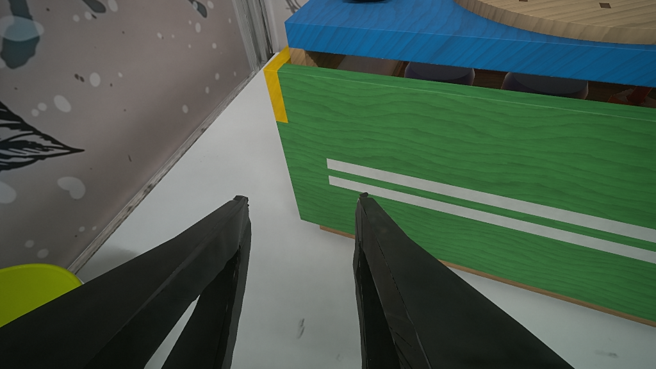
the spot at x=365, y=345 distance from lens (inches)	3.1
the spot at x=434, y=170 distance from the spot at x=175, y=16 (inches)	14.7
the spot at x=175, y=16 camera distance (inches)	14.6
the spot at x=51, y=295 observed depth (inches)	7.9
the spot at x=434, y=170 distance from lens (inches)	6.0
